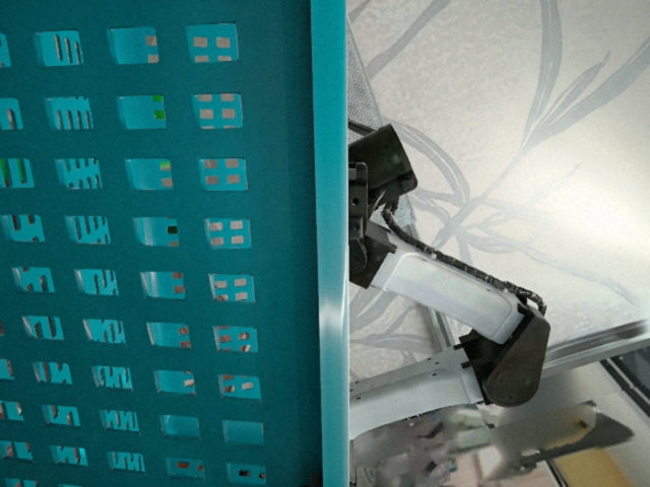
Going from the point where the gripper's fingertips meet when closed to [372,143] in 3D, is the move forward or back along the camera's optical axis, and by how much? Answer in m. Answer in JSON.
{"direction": "forward", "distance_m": 0.373}

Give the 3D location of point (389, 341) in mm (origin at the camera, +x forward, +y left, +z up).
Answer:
(937, -133, -202)

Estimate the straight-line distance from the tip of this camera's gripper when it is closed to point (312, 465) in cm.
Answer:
1.0

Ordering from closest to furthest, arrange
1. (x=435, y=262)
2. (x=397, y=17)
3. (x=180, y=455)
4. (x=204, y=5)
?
(x=204, y=5), (x=180, y=455), (x=435, y=262), (x=397, y=17)

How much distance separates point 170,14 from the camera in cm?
7.2

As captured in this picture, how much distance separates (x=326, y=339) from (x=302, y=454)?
0.034 metres

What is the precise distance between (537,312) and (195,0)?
53.1 cm

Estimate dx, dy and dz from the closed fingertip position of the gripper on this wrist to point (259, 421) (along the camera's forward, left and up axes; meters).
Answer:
(0.000, 0.014, 0.019)

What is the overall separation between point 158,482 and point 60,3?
0.095 m

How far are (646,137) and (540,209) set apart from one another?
0.208m

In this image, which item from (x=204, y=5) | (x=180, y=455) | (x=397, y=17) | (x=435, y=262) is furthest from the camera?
(x=397, y=17)

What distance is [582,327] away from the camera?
914 millimetres

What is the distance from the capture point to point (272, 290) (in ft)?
0.271

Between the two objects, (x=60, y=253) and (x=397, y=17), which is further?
(x=397, y=17)

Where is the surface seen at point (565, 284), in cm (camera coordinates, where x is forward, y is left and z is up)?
(88.6, -46.9, -8.0)

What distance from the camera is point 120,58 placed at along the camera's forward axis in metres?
0.261

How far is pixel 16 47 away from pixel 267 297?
0.199ft

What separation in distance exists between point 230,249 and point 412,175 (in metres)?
0.416

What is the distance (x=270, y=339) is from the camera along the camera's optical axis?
0.280 ft

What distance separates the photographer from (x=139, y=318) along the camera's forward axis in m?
0.088

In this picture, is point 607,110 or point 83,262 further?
point 607,110

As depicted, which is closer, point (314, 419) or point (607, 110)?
point (314, 419)

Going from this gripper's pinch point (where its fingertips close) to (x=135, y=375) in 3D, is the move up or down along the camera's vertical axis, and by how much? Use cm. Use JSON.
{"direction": "up", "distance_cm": 2.8}

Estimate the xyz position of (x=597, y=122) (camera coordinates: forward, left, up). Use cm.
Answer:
(78.5, -47.1, 21.0)

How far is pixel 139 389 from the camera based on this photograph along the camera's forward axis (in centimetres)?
9.3

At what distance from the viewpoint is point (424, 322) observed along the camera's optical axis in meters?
0.921

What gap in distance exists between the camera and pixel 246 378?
1.127 feet
